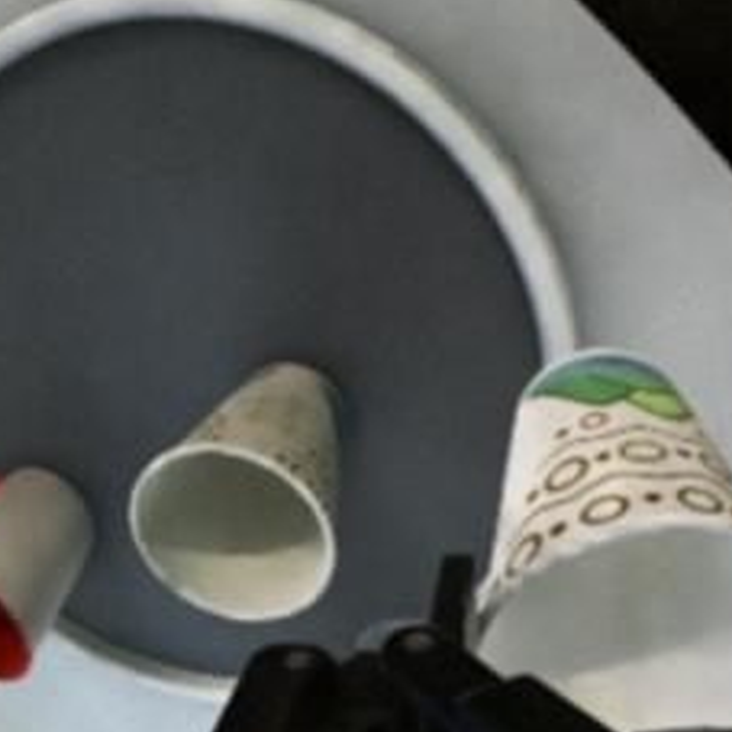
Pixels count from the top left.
From where the camera stands, is pixel <230, 436> or the patterned paper cup near <188, 511> closer? -> Pixel <230, 436>.
Distance of pixel <411, 172> from the lens? -> Approx. 337 millimeters.
So how far away from us is pixel <14, 149> in this picture? -> Approx. 363 millimeters.
depth of pixel <259, 43> -> Approx. 323 millimeters.
Would you say pixel <378, 169> lies more than 500 millimeters from where the camera is? -> No.
camera to pixel <691, 237> distance pls -> Approx. 348 millimeters.
What is the distance between pixel <56, 375> and pixel <14, 149>, measured point to point? -> Approx. 131 millimeters.
Range to pixel <56, 375>? -> Approx. 416 millimeters.
